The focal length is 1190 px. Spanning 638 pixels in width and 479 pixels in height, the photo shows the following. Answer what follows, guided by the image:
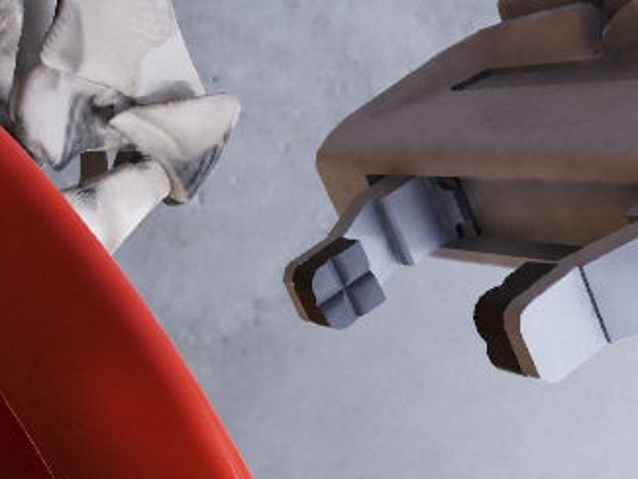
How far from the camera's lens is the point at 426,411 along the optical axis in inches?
43.95

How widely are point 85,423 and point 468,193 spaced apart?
260 millimetres

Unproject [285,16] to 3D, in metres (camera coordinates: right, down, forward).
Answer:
(-0.031, -0.204, 1.092)

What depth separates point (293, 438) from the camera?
1.100 m

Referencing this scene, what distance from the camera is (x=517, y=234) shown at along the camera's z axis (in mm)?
306

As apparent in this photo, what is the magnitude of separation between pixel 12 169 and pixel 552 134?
0.741 feet

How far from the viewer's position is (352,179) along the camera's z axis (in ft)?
1.129

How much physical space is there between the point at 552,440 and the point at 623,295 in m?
0.935

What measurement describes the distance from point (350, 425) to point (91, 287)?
41.79 inches

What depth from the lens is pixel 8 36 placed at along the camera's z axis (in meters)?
0.562

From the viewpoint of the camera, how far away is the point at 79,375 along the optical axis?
0.060 m

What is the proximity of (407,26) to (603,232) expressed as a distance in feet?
2.796

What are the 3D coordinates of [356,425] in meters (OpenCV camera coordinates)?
(0.035, 0.173, 1.108)

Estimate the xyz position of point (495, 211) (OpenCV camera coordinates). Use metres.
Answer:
(0.046, -0.007, 0.308)

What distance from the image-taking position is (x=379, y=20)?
1.103 metres

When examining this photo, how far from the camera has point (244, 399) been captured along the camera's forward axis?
3.588 feet

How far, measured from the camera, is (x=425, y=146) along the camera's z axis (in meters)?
0.313
